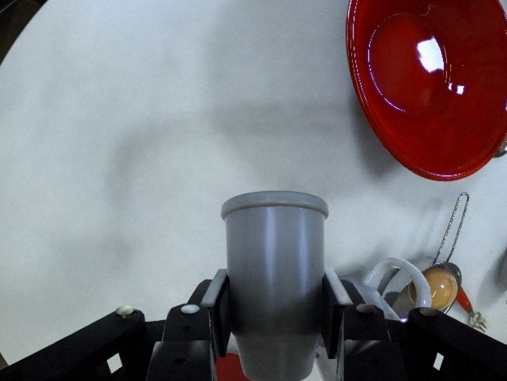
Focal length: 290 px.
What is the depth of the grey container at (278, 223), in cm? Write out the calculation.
True span ≈ 3.4 cm
Edges: (229, 287), (321, 287)
Span in pixels = 321 - 229 = 92 px
Depth = focal length * true span / span in pixels = 290 * 3.4 / 92 = 10.7 cm
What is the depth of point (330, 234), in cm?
23.2
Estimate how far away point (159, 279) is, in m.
0.21
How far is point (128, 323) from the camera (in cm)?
6.8
